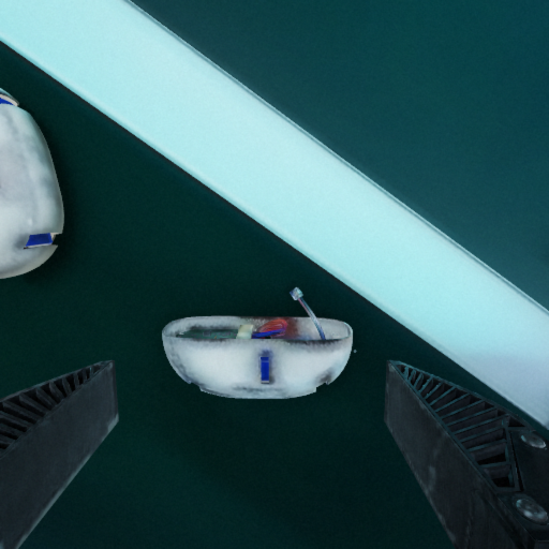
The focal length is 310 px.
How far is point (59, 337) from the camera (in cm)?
18.2
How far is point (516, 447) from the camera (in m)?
0.076
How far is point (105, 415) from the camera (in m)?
0.116
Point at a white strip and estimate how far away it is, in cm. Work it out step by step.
Pixel: (453, 308)
Endpoints: (265, 227), (324, 144)
Span in pixels = √((324 − 265)² + (227 − 144)²) = 102 px
Actual span ≈ 5.3 cm
Distance from the camera = focal length × actual span / span in pixels = 310 × 5.3 / 102 = 16.1 cm
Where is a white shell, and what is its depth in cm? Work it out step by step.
Pixel: (233, 344)
Endpoints: (178, 374), (350, 327)
Span in pixels = √((350 − 178)² + (374 − 327)²) = 178 px
Actual span ≈ 9.2 cm
Distance from the camera = focal length × actual span / span in pixels = 310 × 9.2 / 178 = 16.0 cm
